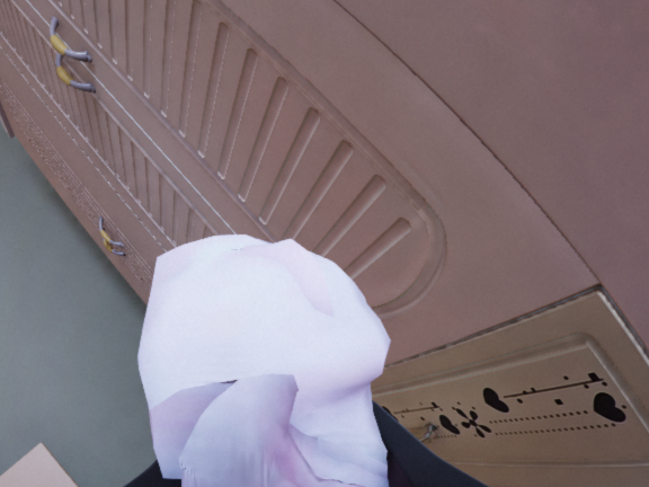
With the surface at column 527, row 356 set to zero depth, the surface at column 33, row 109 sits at 32.7 in.
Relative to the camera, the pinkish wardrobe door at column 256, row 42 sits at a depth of 15.3 in.
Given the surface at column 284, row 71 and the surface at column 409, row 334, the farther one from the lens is the surface at column 409, row 334.
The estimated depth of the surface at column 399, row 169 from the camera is 14.4 in.
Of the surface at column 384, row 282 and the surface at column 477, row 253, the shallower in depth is the surface at column 477, row 253.
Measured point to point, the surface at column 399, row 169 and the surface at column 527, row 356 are 7.1 in apart.
